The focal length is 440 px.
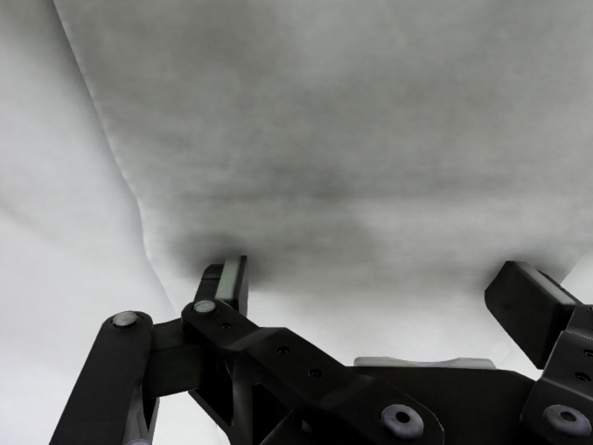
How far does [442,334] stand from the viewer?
0.625 feet

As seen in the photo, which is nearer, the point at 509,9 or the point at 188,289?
the point at 509,9

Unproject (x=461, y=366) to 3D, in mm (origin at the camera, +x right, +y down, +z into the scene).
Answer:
(36, 31, 96)

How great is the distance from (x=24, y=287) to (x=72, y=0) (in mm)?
126

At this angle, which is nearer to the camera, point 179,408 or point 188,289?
point 188,289

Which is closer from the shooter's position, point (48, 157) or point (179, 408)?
point (48, 157)

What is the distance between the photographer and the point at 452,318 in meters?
0.181

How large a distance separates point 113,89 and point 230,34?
0.102ft

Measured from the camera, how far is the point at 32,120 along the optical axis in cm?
11.7

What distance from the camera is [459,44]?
0.330 ft

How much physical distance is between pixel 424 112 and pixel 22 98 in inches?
4.09

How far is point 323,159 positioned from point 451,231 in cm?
4.9

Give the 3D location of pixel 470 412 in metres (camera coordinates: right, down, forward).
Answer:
(0.033, 0.036, 0.084)

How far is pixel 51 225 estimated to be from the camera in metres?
0.146

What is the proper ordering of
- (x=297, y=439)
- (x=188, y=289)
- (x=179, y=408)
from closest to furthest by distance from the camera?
(x=297, y=439) → (x=188, y=289) → (x=179, y=408)

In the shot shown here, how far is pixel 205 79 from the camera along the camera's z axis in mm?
103

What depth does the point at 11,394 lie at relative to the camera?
0.242m

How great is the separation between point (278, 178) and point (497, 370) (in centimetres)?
7.2

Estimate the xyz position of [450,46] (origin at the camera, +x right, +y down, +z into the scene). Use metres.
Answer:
(0.035, -0.040, 0.101)

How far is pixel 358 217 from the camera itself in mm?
135

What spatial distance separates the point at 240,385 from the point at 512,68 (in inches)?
3.75

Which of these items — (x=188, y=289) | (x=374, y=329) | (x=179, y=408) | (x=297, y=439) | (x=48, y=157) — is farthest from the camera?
(x=179, y=408)

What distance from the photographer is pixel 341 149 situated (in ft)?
0.388
